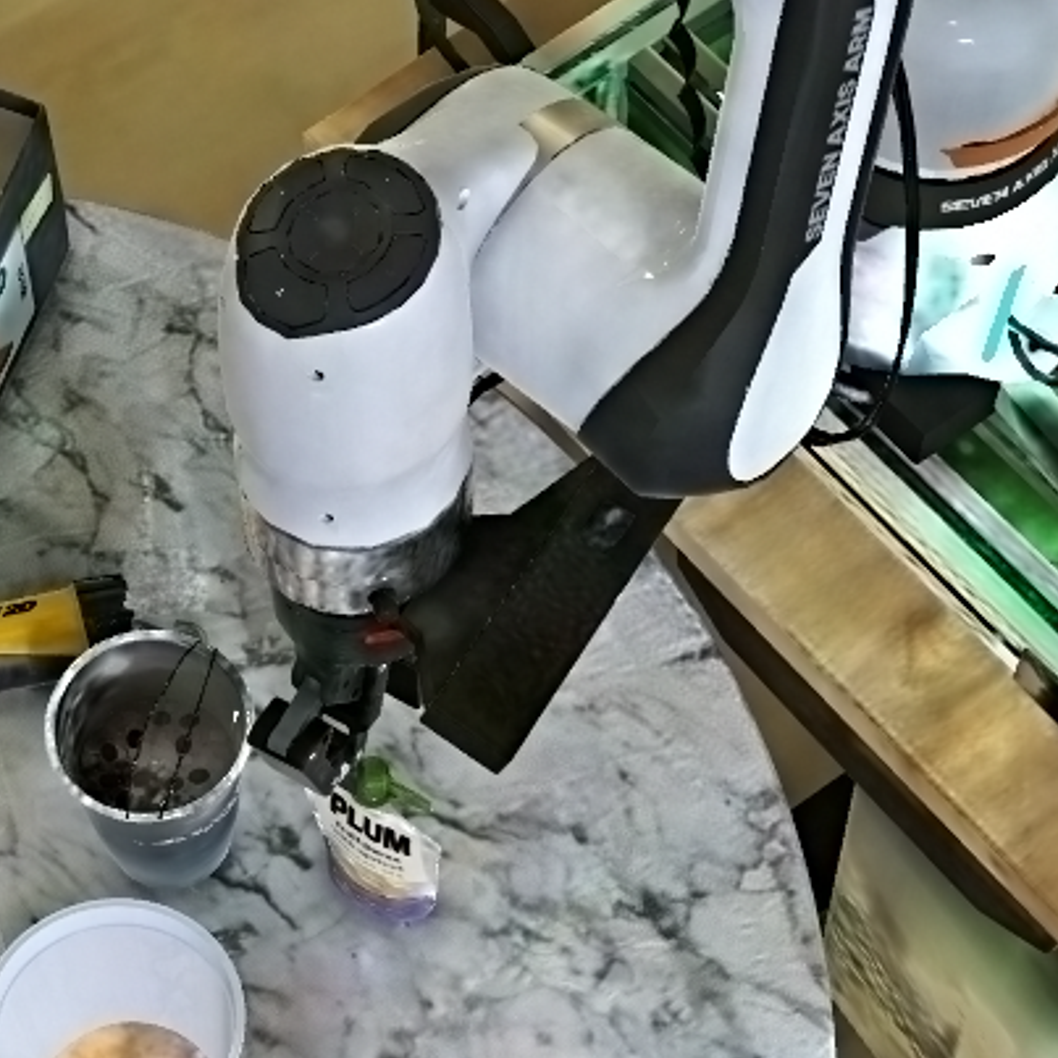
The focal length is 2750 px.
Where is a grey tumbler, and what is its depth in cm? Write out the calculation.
Location: (203, 762)
Edge pixels: (45, 738), (241, 773)
Span in pixels = sqrt((241 - 45)^2 + (773 - 738)^2) = 199 px
Actual span ≈ 9.3 cm
Distance from the camera = focal length * actual span / span in pixels = 2750 * 9.3 / 199 = 128.5 cm
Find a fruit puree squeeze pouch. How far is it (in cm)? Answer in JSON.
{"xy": [368, 844], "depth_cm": 128.6}
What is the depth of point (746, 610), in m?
1.36
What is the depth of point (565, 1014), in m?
1.32
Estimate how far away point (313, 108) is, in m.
2.50
